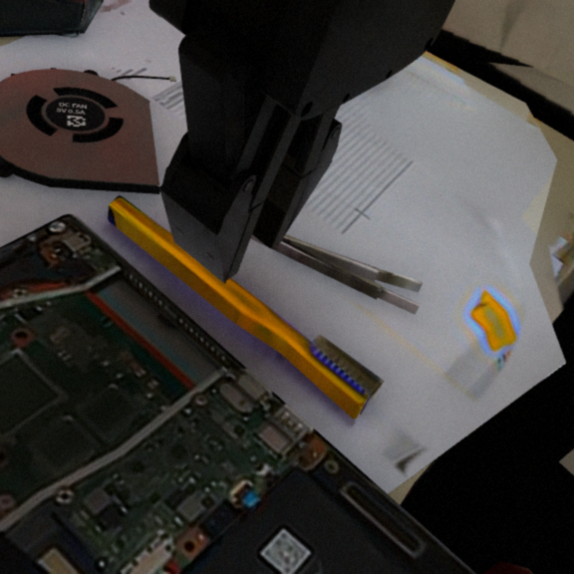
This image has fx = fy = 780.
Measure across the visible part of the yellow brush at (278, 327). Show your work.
True size: about 13.9 cm
Opposite edges: (115, 197), (370, 401)
Size in the image = sqrt((370 - 115)^2 + (401 - 197)^2) = 327 px
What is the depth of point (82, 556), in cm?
22.1
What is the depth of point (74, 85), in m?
0.396
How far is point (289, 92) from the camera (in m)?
0.196
